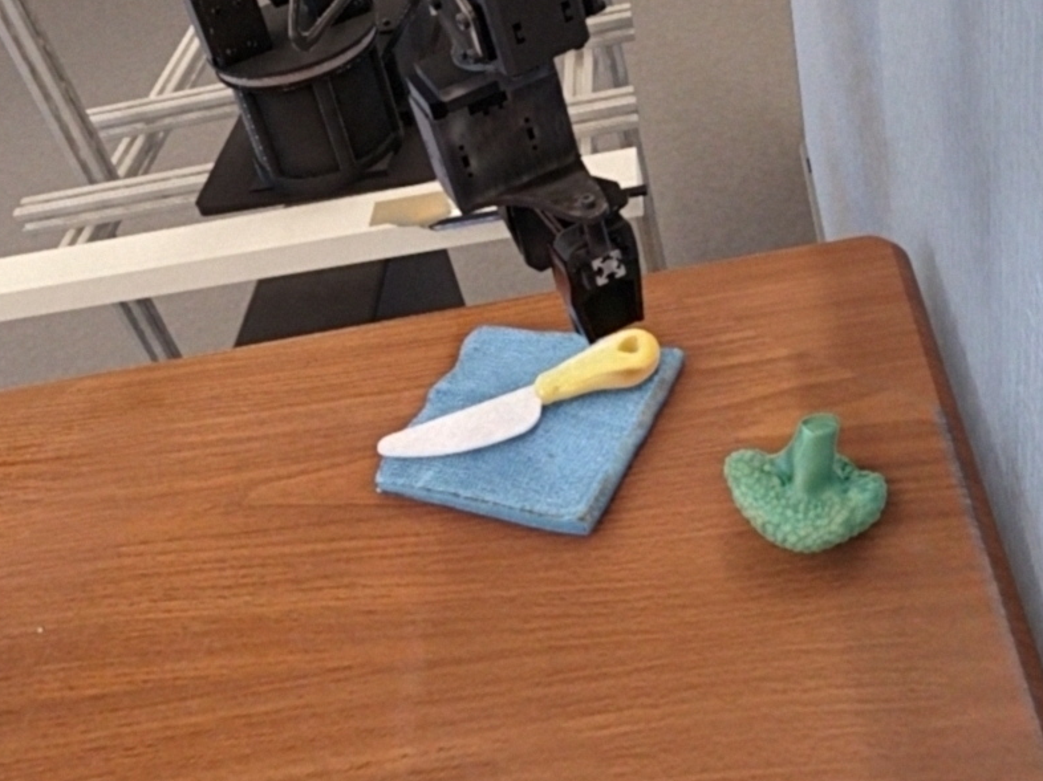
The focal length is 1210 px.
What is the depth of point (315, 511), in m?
0.509
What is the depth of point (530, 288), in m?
1.653
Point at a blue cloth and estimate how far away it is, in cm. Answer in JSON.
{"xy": [540, 474], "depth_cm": 48.3}
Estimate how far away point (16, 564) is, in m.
0.526
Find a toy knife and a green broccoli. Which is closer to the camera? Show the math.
Toy knife: at (579, 373), depth ~ 51.1 cm
Green broccoli: at (811, 504), depth ~ 41.1 cm
Compare the depths: 41.1 < 51.1
Closer: green broccoli
